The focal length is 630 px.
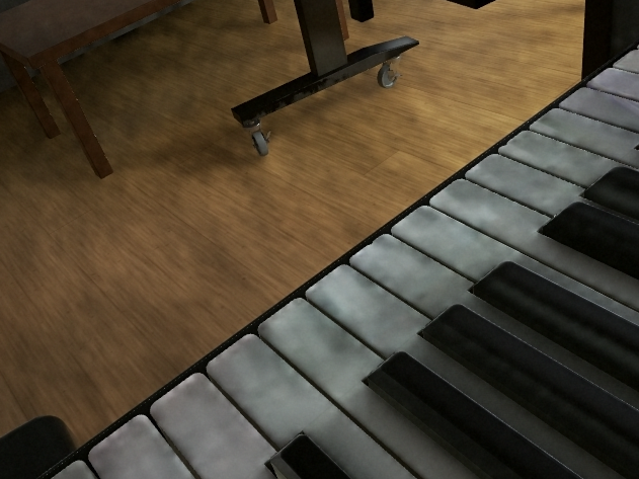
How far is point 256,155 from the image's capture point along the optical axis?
6.031ft

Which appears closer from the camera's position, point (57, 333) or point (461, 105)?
point (57, 333)

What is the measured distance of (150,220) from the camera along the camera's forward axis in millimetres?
1699

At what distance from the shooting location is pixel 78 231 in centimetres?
173.4

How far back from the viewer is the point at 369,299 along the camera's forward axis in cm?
23.7

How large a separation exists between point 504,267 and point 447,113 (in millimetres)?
1635

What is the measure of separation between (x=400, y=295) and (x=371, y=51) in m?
1.744

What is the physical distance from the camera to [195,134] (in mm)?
2021

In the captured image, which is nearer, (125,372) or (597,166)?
(597,166)

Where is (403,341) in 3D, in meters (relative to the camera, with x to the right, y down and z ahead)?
(0.029, 0.035, 0.219)

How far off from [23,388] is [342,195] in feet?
2.754

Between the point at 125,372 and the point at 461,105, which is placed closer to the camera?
the point at 125,372

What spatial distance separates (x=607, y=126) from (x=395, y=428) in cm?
18.3

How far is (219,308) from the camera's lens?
137.6 centimetres

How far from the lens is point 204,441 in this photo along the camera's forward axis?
8.01 inches

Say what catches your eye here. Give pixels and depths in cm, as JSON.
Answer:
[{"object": "piano key", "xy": [608, 105], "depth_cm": 30.4}]

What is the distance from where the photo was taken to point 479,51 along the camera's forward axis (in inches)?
80.17

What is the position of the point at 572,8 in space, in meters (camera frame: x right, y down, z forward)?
(0.848, -0.773, 2.126)
